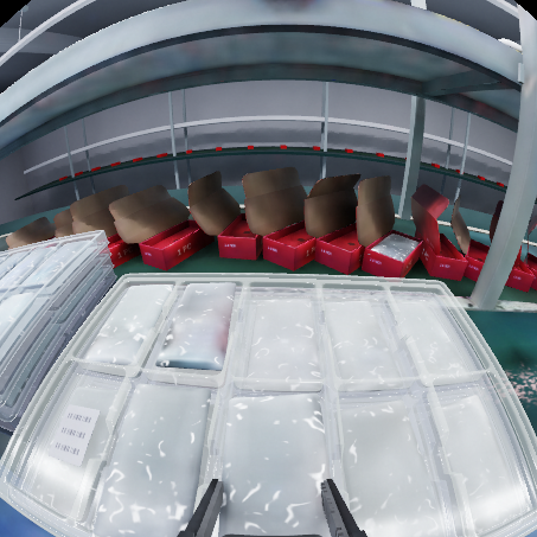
Query: How far ahead of the fingertips is the grey slanting strut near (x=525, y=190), measured along the gripper's pointing direction?
Result: Approx. 2.4 in
Query: Is the gripper going to be short of the red box near (x=371, y=227) even after moving 24 in in the direction it points? (Y/N)
Result: N
Query: alignment move for the grey slanting strut?
Result: Right by 13.7 in, up by 10.8 in
Query: What is the full left/right, up/down, forward/back move of the jaws toward the spot at (x=178, y=349)?
Result: Left by 3.1 in, up by 3.2 in, forward by 3.0 in
